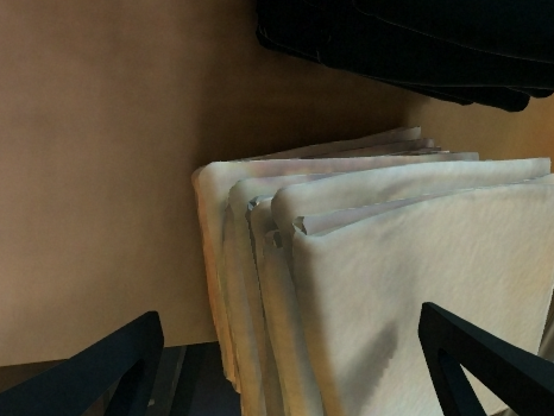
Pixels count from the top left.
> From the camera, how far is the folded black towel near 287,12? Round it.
14 centimeters
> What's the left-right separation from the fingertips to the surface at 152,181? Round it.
7 centimeters to the left
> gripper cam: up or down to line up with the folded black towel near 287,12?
up
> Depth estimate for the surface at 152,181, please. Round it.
18 centimeters
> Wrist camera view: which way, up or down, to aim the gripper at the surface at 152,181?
up
